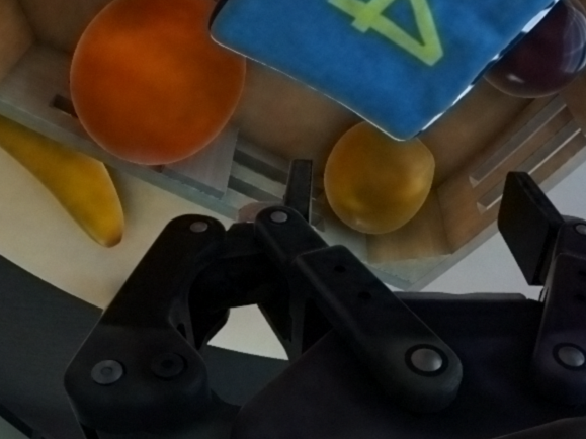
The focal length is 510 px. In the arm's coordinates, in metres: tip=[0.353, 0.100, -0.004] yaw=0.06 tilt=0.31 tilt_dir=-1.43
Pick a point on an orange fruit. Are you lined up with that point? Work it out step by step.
Orange fruit: at (130, 83)
Spot straight below the gripper: (384, 56)
Gap right in the picture ≈ -0.096 m
Gap up in the picture ≈ 0.026 m (measured parallel to the ground, though from here the point appears below the landing spot)
Picture right, in the arm's axes = (cos(yaw), sin(yaw)) = (cos(0.06), sin(0.06)) = (0.998, 0.060)
Picture up, in the arm's axes = (-sin(yaw), cos(yaw)) = (-0.060, 0.998)
Move = gap right × picture right + gap up × picture up = -0.096 × (0.998, 0.060) + 0.026 × (-0.060, 0.998) = (-0.097, 0.020) m
Target = tip + move = (0.353, 0.100) + (-0.097, 0.020) = (0.256, 0.120) m
Length of the move = √((-0.097)² + 0.020²) = 0.099 m
Lined up (within 0.02 m)? 0.099 ≥ 0.02, so no
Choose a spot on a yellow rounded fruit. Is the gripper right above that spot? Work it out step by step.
Yellow rounded fruit: at (368, 198)
Spot straight below the gripper: (384, 56)
Gap right in the picture ≈ -0.004 m
Gap up in the picture ≈ -0.053 m
Picture right, in the arm's axes = (cos(yaw), sin(yaw)) = (cos(0.06), sin(0.06)) = (0.998, 0.060)
Picture up, in the arm's axes = (-sin(yaw), cos(yaw)) = (-0.060, 0.998)
Move = gap right × picture right + gap up × picture up = -0.004 × (0.998, 0.060) + (-0.053) × (-0.060, 0.998) = (-0.001, -0.053) m
Target = tip + move = (0.353, 0.100) + (-0.001, -0.053) = (0.352, 0.047) m
Length of the move = √((-0.001)² + (-0.053)²) = 0.053 m
Lined up (within 0.02 m)? 0.053 ≥ 0.02, so no
